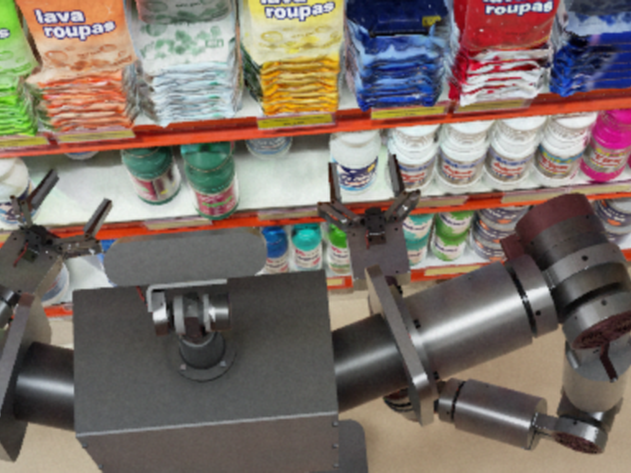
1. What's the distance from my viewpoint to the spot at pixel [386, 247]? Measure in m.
about 1.94 meters
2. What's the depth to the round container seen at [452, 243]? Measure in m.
about 2.49 meters
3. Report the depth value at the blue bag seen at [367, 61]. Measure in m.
about 1.78 meters
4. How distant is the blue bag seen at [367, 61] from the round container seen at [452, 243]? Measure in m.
about 0.77 meters
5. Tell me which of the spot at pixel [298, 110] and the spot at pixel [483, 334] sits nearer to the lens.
the spot at pixel [483, 334]
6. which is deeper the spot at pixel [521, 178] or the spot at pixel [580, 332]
the spot at pixel [521, 178]
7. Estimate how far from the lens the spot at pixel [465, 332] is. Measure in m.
about 1.50 meters
